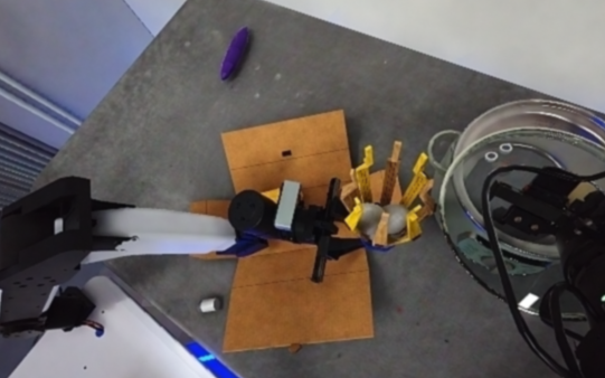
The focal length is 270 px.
lens-to-point at (388, 128) distance: 22.8 inches.
estimated 3D distance, the point at (235, 208) to the point at (388, 128): 14.6 inches.
sensor-to-point at (541, 311) distance: 7.5 inches.
